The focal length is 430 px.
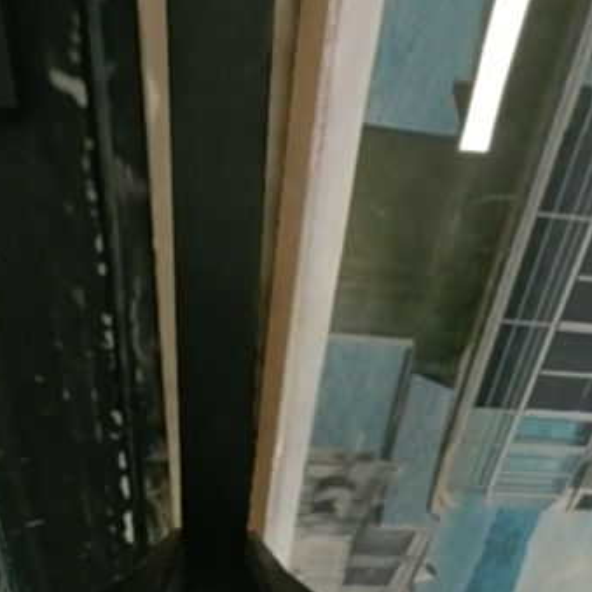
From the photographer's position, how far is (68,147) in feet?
0.504

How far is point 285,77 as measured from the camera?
0.522ft

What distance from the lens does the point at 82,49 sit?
0.154 m

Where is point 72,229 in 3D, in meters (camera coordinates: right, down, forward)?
(-0.079, -0.016, 0.155)

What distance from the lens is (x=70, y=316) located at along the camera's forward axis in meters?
0.158

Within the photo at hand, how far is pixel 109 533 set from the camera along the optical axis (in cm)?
16.8

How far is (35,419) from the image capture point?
15.8 centimetres

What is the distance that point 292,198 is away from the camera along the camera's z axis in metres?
0.157

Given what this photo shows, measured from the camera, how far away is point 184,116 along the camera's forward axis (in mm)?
99

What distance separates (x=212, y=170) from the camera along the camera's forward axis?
101 mm
